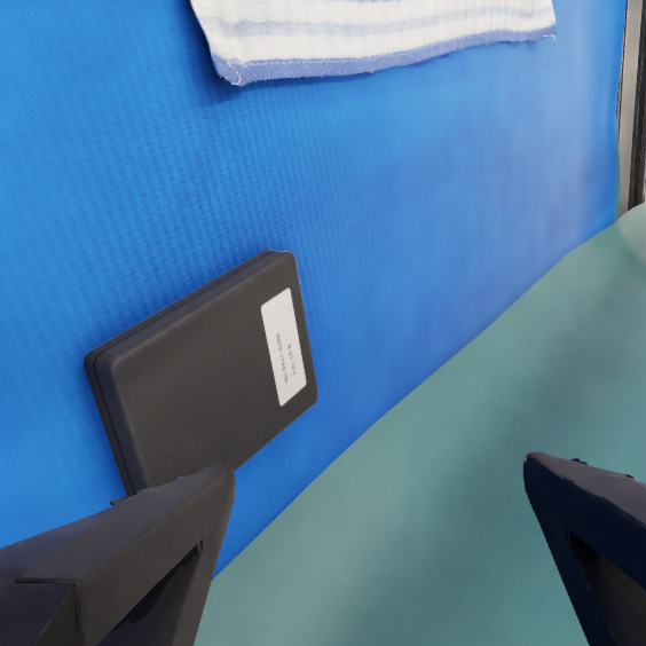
What two moves in the plane normal to the approach direction would put the TCP in line with pixel (324, 174)?

0.020 m left, then 0.032 m up

The black rectangular slab: how far in front of the fingers, along the direction the hand points?

Approximately 0.085 m

gripper has to go left to reach the black rectangular slab? Yes or no?

Yes

Which side of the fingers is pixel (88, 296) on, and how far over?

0.086 m left

How far do I need to slide sideways to line up with pixel (52, 477)?

0.097 m left

